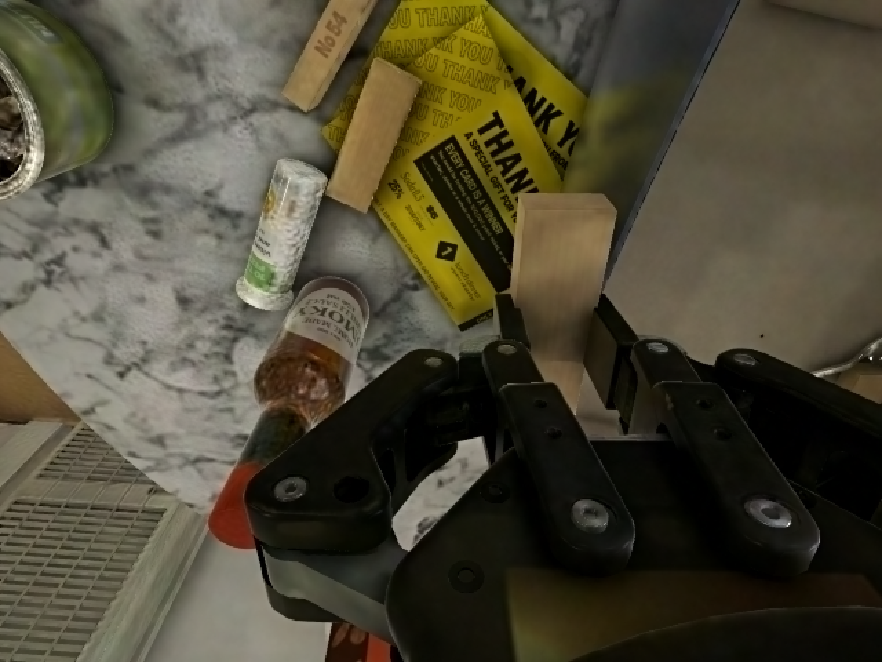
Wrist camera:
To center the brown sauce bottle at (302, 363) on the tool axis, the gripper moves 0.11 meters left and 0.05 meters down.
The left/right gap between the gripper fingers and the wooden block at (387, 122) measures 0.06 meters left.
In the eye-in-hand camera, the up/down gap between the gripper's aim and the leaflet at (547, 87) is 0.07 meters up.
The wooden block at (387, 122) lies at roughly 0.26 meters from the camera.
